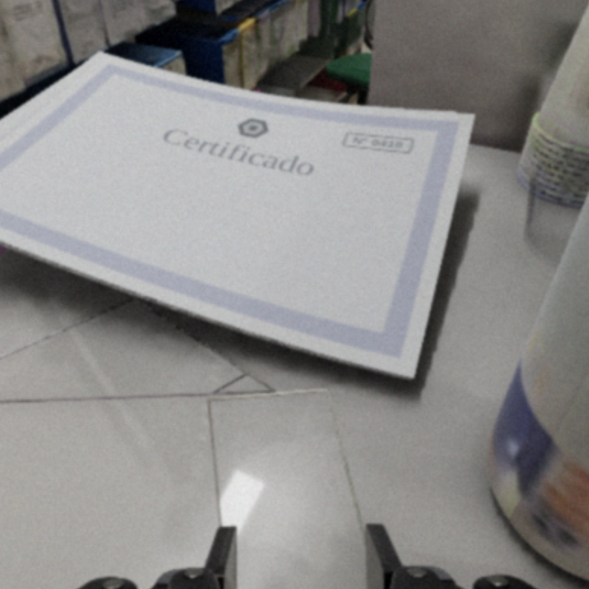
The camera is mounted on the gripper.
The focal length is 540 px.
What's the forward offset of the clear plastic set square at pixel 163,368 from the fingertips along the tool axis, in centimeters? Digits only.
9.4
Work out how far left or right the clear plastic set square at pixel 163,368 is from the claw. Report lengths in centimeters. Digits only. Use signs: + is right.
-6.9
